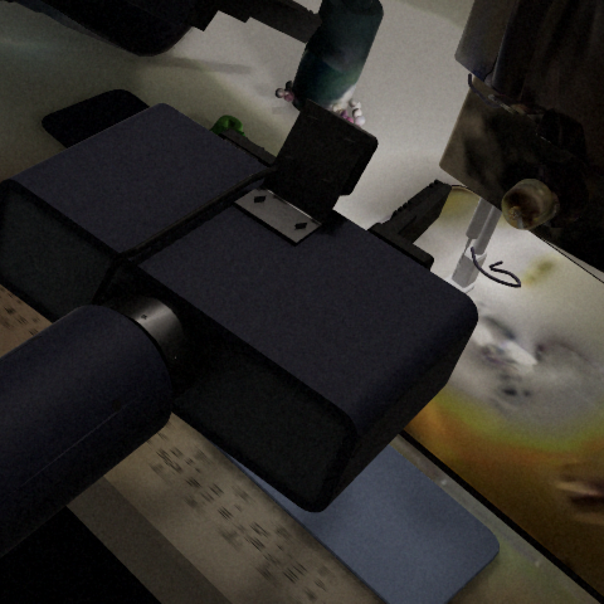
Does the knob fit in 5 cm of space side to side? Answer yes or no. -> Yes.
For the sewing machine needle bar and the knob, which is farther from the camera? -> sewing machine needle bar
